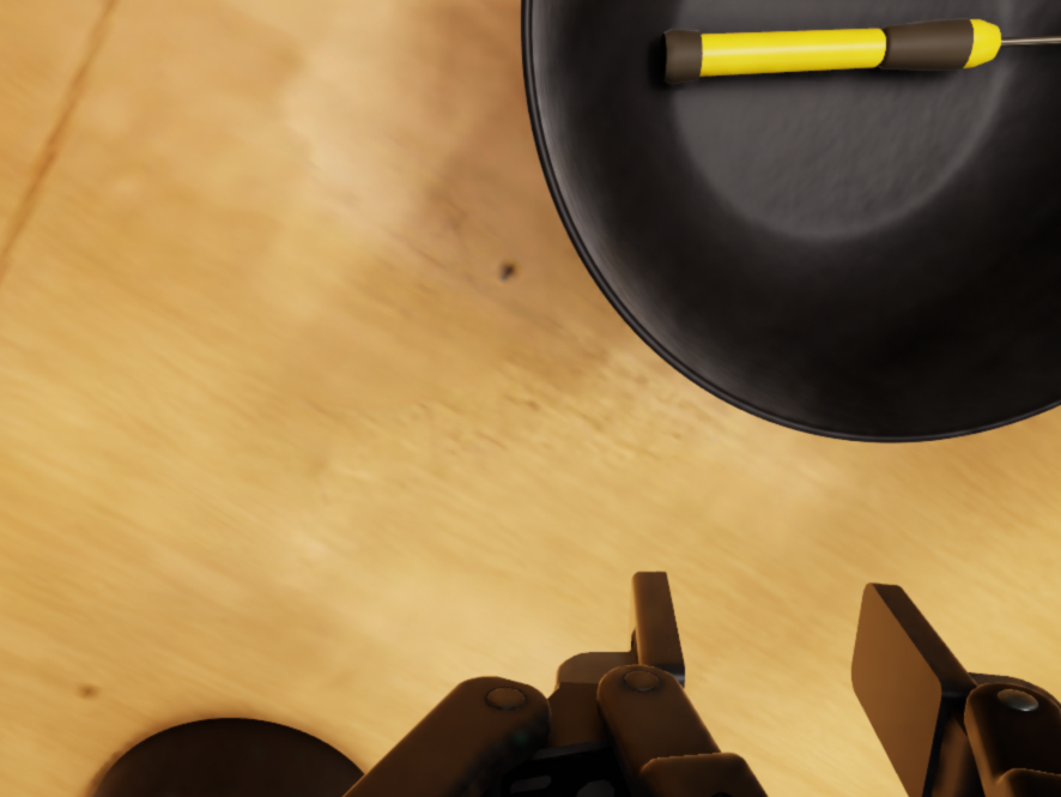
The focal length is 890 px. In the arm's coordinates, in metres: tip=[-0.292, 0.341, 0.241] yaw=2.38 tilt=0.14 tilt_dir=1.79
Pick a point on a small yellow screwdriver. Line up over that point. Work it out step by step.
Small yellow screwdriver: at (675, 48)
Going straight down, the gripper lands at: (631, 380)
Gap right in the picture: about -0.006 m, after correcting for the viewing angle (in raw pixels, the point is right of the landing spot)
Gap up in the picture: about 0.103 m
Picture right, in the arm's axes = (cos(yaw), sin(yaw)) = (cos(2.38), sin(2.38)) = (-0.724, 0.690)
Picture up, in the arm's axes = (-sin(yaw), cos(yaw)) = (-0.690, -0.724)
Move = gap right * picture right + gap up * picture up = -0.006 * (-0.724, 0.690) + 0.103 * (-0.690, -0.724) = (-0.067, -0.079) m
New position = tip + move = (-0.292, 0.341) + (-0.067, -0.079) = (-0.359, 0.262) m
Length of the move = sqrt((-0.067)^2 + (-0.079)^2) = 0.104 m
Lined up already (within 0.02 m)? 0.104 >= 0.02, so no
